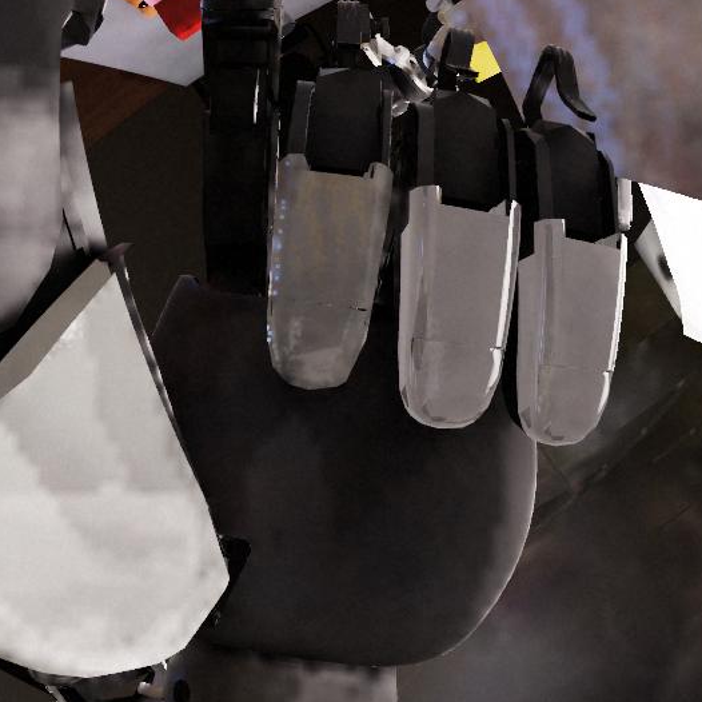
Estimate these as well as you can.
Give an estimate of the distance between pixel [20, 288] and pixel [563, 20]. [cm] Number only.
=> 16.5
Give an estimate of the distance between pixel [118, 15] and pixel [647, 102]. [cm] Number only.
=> 39.7
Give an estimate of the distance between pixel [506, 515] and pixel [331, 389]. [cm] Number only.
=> 4.4
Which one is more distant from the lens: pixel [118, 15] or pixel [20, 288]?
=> pixel [118, 15]
